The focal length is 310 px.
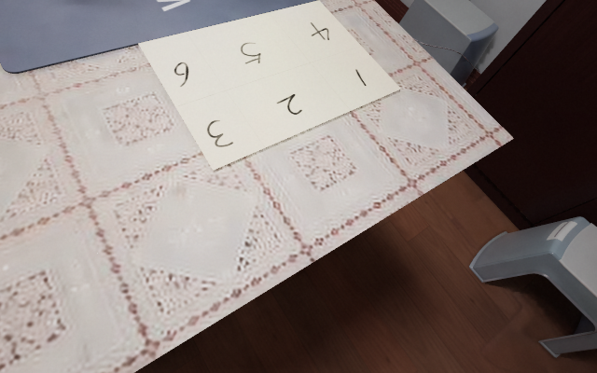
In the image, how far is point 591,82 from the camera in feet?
2.766

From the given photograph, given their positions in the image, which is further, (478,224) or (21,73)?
(478,224)

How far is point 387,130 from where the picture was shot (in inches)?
14.27

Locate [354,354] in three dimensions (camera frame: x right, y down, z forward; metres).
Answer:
(0.167, 0.508, 0.933)

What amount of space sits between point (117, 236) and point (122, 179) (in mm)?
54

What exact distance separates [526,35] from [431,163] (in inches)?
34.64

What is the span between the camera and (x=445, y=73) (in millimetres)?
428

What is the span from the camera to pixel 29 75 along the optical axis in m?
0.315

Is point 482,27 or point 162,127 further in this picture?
point 482,27

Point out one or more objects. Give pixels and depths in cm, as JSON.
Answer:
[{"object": "numbered paper sheet", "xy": [320, 65], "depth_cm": 39.0}, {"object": "stool", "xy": [529, 251], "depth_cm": 94.2}]

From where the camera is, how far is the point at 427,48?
1.370m

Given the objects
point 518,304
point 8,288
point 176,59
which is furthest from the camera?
point 518,304

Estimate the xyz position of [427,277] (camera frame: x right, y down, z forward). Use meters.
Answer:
(0.453, 0.319, 1.085)

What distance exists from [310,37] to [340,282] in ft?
2.666

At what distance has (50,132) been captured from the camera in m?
0.291

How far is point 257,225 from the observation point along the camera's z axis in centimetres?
28.3

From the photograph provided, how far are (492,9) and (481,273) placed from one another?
44.31 inches

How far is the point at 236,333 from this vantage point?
0.908 m
